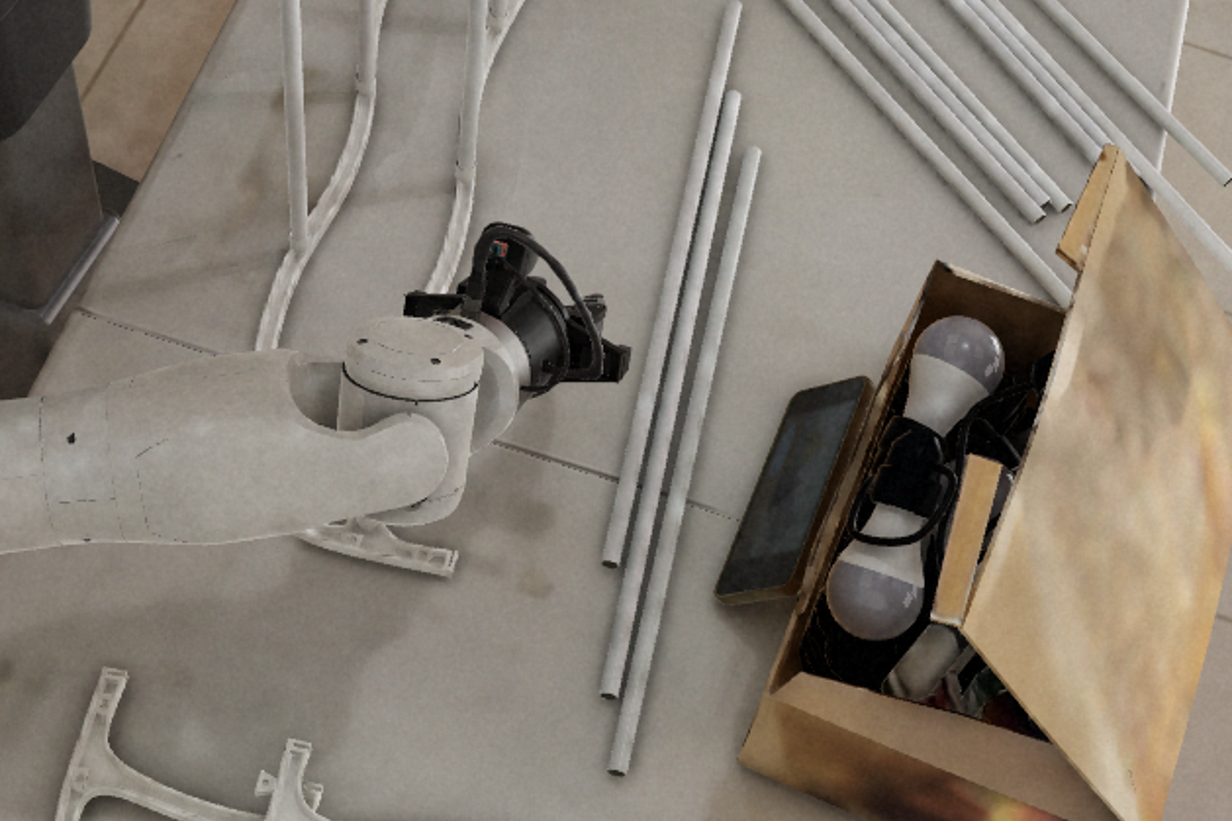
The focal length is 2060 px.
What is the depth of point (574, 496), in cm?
139.4
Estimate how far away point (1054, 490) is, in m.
1.120
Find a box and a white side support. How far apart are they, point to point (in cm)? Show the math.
Box: pixel (1068, 631), depth ≈ 112.0 cm
White side support: pixel (292, 818), depth ≈ 121.4 cm
Gap in the image plane ≈ 45.3 cm
Depth gap = 121.4 − 112.0 = 9.4 cm
Total distance = √(gap in the image plane² + depth gap²) = √(45.3² + 9.4²) = 46.3 cm
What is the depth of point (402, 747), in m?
1.289
